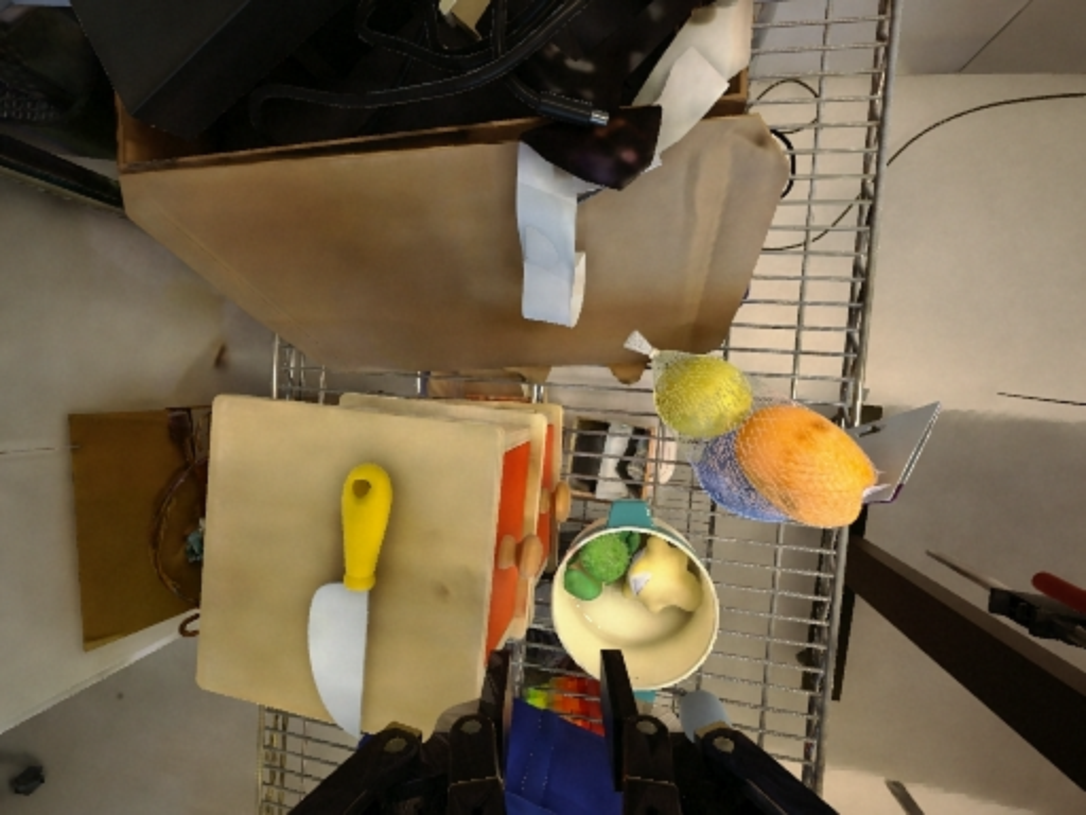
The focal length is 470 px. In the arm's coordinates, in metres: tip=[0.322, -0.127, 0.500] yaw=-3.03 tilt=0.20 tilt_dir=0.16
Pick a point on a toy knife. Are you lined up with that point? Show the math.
Toy knife: pixel (372, 512)
Going straight down, the gripper lands at: (618, 455)
Gap right in the picture ≈ -0.084 m
Gap up in the picture ≈ 0.050 m (measured parallel to the ground, though from here the point appears below the landing spot)
Picture right, in the arm's axes = (cos(yaw), sin(yaw)) = (cos(-3.03), sin(-3.03)) = (-0.994, -0.111)
Picture up, in the arm's axes = (-sin(yaw), cos(yaw)) = (0.111, -0.994)
Move = gap right × picture right + gap up × picture up = -0.084 × (-0.994, -0.111) + 0.050 × (0.111, -0.994) = (0.089, -0.040) m
Target = tip + move = (0.322, -0.127) + (0.089, -0.040) = (0.411, -0.167) m
Length of the move = √(0.089² + (-0.040)²) = 0.098 m
Lined up (within 0.02 m)? 0.098 ≥ 0.02, so no
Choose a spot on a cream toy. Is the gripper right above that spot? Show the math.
Cream toy: pixel (656, 584)
Going straight down, the gripper lands at: (618, 455)
Gap right in the picture ≈ 0.045 m
Gap up in the picture ≈ -0.054 m
Picture right, in the arm's axes = (cos(yaw), sin(yaw)) = (cos(-3.03), sin(-3.03)) = (-0.994, -0.111)
Picture up, in the arm's axes = (-sin(yaw), cos(yaw)) = (0.111, -0.994)
Move = gap right × picture right + gap up × picture up = 0.045 × (-0.994, -0.111) + (-0.054) × (0.111, -0.994) = (-0.051, 0.049) m
Target = tip + move = (0.322, -0.127) + (-0.051, 0.049) = (0.271, -0.078) m
Length of the move = √((-0.051)² + 0.049²) = 0.071 m
Lined up (within 0.02 m)? 0.071 ≥ 0.02, so no
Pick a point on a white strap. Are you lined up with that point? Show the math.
White strap: pixel (563, 274)
Going straight down, the gripper lands at: (618, 455)
Gap right in the picture ≈ -0.008 m
Gap up in the picture ≈ 0.160 m
Picture right, in the arm's axes = (cos(yaw), sin(yaw)) = (cos(-3.03), sin(-3.03)) = (-0.994, -0.111)
Picture up, in the arm's axes = (-sin(yaw), cos(yaw)) = (0.111, -0.994)
Move = gap right × picture right + gap up × picture up = -0.008 × (-0.994, -0.111) + 0.160 × (0.111, -0.994) = (0.026, -0.158) m
Target = tip + move = (0.322, -0.127) + (0.026, -0.158) = (0.348, -0.285) m
Length of the move = √(0.026² + (-0.158)²) = 0.160 m
Lined up (within 0.02 m)? 0.160 ≥ 0.02, so no
